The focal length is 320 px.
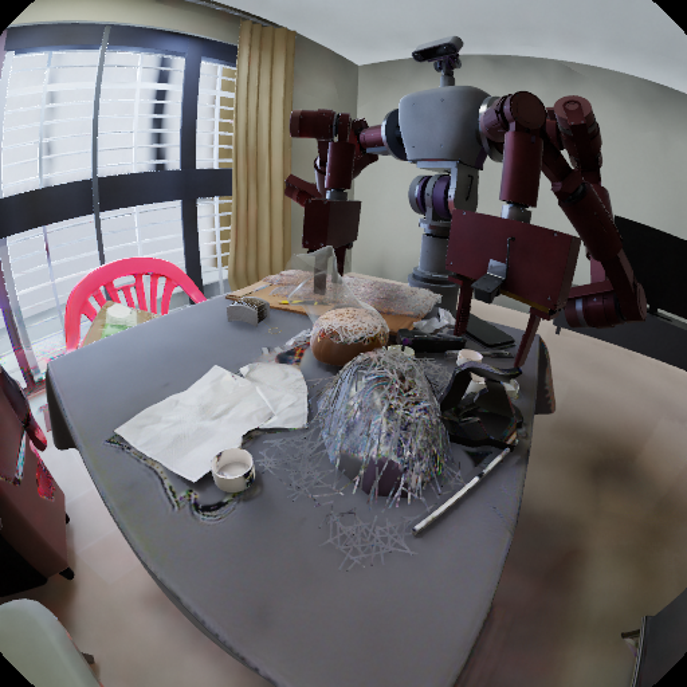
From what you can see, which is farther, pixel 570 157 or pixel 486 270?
pixel 570 157

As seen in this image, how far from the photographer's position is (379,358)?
35.8cm

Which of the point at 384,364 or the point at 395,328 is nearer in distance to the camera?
the point at 384,364

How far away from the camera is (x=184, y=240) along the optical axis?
2.06m

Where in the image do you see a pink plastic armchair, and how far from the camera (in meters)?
(90, 281), 0.816 meters

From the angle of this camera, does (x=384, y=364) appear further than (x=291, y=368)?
No

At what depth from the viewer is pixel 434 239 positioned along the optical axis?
2.657ft

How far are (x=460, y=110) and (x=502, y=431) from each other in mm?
713

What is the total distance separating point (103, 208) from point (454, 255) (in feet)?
6.89

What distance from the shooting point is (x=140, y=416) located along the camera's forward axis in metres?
0.31

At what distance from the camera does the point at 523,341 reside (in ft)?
1.10

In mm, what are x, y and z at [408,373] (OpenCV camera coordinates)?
(71, 33, 343)

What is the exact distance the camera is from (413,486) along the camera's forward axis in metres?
0.25

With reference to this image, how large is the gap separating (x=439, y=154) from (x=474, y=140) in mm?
99

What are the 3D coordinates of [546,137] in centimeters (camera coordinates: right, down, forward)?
(25.7, -26.1, 28.5)

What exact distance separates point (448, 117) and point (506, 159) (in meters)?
0.48

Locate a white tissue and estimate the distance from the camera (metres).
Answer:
(205, 430), 0.309 metres

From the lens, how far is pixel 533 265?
295mm

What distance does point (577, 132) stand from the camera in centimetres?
39.1
